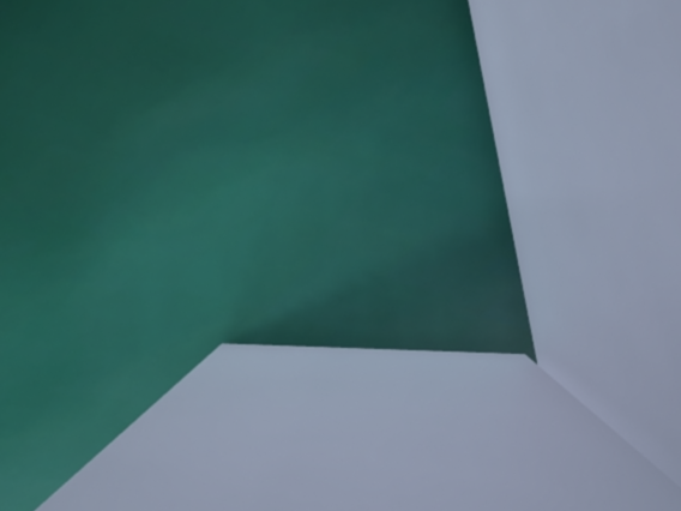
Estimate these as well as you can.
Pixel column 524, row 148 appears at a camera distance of 256 millimeters.
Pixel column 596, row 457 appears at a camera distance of 174 millimeters.
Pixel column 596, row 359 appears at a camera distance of 217 millimeters.
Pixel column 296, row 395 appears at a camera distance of 227 millimeters.
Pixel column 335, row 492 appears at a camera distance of 148 millimeters.
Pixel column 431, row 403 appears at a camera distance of 221 millimeters.
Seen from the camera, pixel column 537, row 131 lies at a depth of 233 millimeters.
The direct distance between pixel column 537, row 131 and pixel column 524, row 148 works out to 23 millimeters.
